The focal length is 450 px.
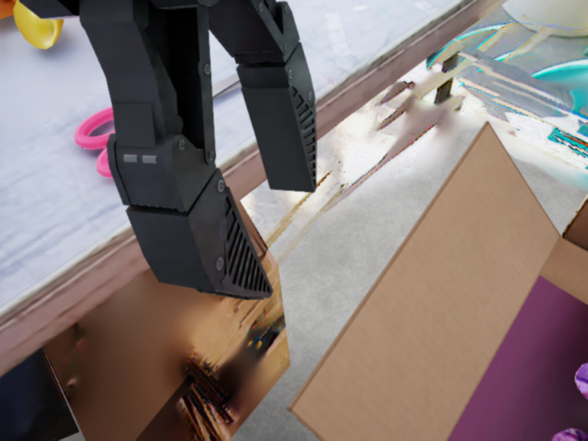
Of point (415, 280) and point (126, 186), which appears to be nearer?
point (126, 186)

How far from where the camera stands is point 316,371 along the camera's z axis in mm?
277

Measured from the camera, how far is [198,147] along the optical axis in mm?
144

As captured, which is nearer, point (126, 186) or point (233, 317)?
point (126, 186)

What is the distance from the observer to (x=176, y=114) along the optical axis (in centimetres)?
13.5

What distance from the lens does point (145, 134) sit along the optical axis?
0.13 meters

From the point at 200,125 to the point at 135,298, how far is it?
45.7cm

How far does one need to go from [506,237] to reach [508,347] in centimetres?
13.2

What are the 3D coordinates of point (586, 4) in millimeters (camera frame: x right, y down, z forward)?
(940, -694, 1442)

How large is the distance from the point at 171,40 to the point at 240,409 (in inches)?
30.35

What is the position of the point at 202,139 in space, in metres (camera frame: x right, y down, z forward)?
(-0.029, -0.026, 0.143)

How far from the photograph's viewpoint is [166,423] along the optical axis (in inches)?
20.70

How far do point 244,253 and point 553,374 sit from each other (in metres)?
0.40

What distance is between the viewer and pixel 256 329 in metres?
0.66

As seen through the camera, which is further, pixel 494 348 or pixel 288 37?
pixel 494 348

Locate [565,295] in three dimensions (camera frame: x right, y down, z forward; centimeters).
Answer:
(28.9, 8.0, 47.8)

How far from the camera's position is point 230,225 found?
0.547 feet

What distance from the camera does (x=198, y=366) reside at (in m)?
0.52

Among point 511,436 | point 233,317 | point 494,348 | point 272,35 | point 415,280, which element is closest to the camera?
point 272,35

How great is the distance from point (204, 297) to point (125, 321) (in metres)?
0.10

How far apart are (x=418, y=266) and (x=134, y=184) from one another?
239 millimetres

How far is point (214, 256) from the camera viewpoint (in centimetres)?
15.7

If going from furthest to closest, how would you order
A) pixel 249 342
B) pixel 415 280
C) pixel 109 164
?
1. pixel 249 342
2. pixel 415 280
3. pixel 109 164
